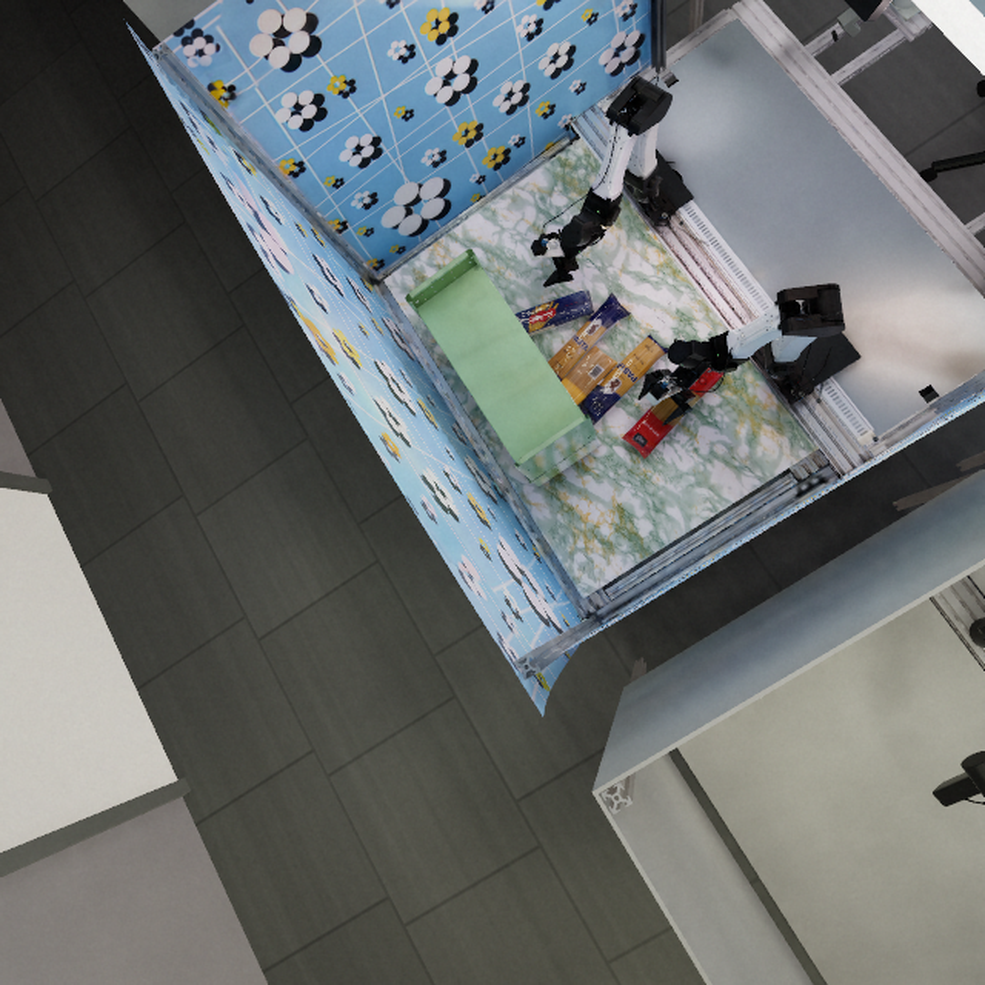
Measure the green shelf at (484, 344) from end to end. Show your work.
True size: about 58.2 cm
Edge pixels: (435, 274), (569, 466)
Size in pixels = sqrt((569 - 435)^2 + (466 - 274)^2) = 234 px
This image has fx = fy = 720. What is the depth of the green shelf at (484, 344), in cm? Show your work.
Distance = focal length * true size / size in pixels = 720 * 58.2 / 234 = 179.1 cm
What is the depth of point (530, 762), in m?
2.61
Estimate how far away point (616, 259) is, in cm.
198.9
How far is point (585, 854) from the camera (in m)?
2.53
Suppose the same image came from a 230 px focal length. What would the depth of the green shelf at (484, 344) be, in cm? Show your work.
Distance = focal length * true size / size in pixels = 230 * 58.2 / 234 = 57.2 cm
